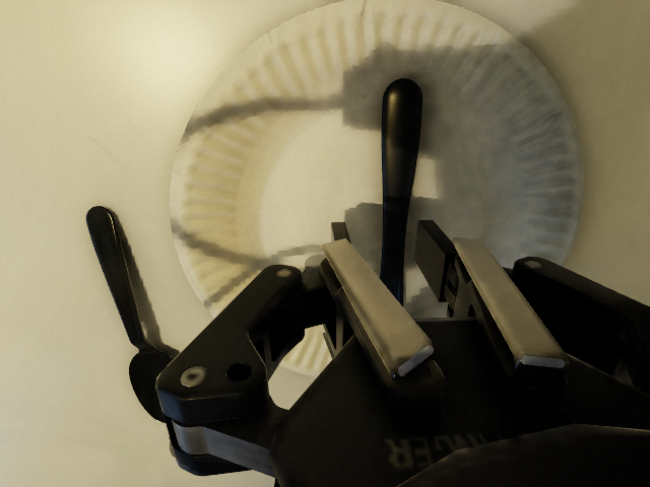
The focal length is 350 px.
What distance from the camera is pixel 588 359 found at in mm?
108

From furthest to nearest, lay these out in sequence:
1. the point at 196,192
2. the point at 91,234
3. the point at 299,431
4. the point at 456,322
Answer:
the point at 91,234 → the point at 196,192 → the point at 456,322 → the point at 299,431

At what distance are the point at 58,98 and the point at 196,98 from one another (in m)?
0.069

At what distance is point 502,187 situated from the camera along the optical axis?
204 millimetres

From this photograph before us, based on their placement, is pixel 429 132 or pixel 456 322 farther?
pixel 429 132

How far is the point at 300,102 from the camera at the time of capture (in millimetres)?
179

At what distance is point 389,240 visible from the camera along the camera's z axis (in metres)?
0.208

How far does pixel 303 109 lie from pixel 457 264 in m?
0.111

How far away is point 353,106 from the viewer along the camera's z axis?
7.28 inches

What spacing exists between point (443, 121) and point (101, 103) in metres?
0.178

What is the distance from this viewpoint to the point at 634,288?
24.2 cm

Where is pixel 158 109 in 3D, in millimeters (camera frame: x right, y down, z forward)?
(-86, -70, 184)

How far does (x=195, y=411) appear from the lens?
0.075 metres

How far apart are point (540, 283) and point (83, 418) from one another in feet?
1.070

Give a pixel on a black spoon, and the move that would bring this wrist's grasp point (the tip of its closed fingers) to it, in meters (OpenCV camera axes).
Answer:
(109, 244), offset (-0.153, 0.002, 0.036)

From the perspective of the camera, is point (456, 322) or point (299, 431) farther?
point (456, 322)

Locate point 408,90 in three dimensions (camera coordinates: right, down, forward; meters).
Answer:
(0.042, -0.076, 0.177)

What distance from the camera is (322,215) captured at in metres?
0.210
